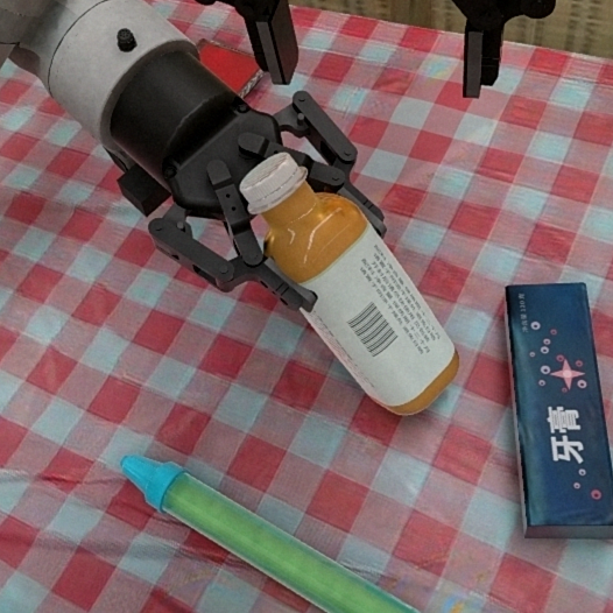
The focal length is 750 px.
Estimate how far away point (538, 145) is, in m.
0.622
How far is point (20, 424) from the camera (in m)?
0.549
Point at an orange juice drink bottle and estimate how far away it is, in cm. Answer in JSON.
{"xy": [326, 261], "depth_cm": 42.6}
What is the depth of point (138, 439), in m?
0.529
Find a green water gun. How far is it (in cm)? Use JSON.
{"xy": [283, 555], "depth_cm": 44.3}
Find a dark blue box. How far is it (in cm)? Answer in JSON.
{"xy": [582, 509], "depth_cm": 42.6}
